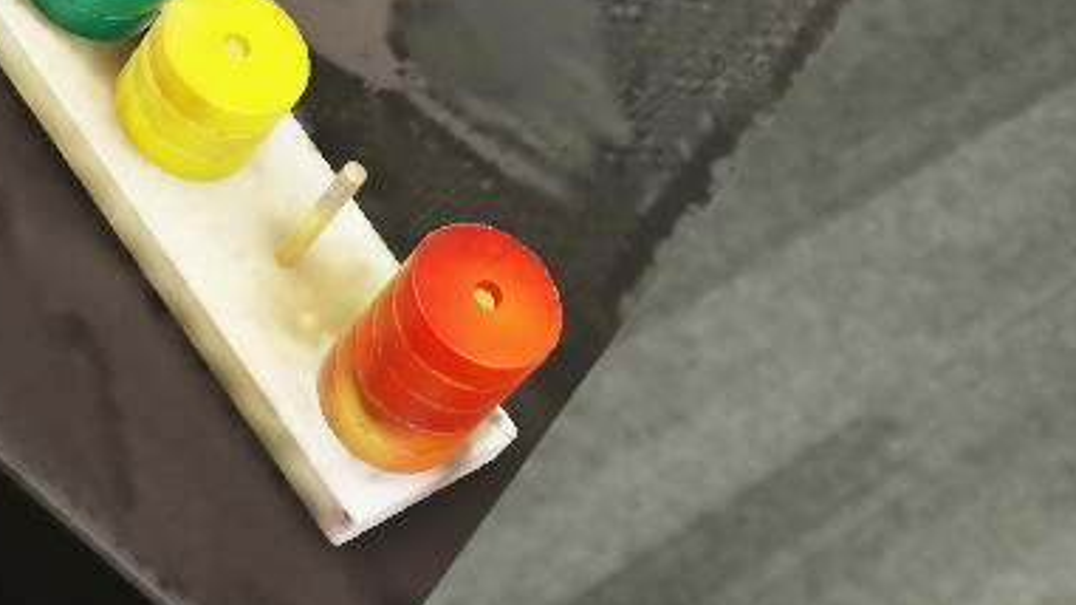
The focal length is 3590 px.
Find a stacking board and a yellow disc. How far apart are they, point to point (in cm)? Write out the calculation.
Stacking board: at (272, 236), depth ~ 82.1 cm
Yellow disc: at (281, 72), depth ~ 80.7 cm
Gap in the image plane ~ 3.7 cm
Depth gap = 82.1 - 80.7 = 1.4 cm
Straight-line distance = sqrt(gap in the image plane**2 + depth gap**2) = sqrt(3.7**2 + 1.4**2) = 4.0 cm
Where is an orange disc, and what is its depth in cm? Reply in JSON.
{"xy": [345, 431], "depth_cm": 79.4}
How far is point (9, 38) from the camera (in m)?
0.824
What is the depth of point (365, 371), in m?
0.782
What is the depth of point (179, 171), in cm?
81.5
